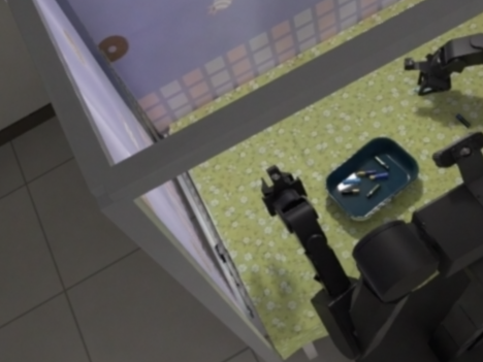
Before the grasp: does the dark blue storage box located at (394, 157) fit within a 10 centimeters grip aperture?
no
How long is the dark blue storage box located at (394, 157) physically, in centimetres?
24 centimeters
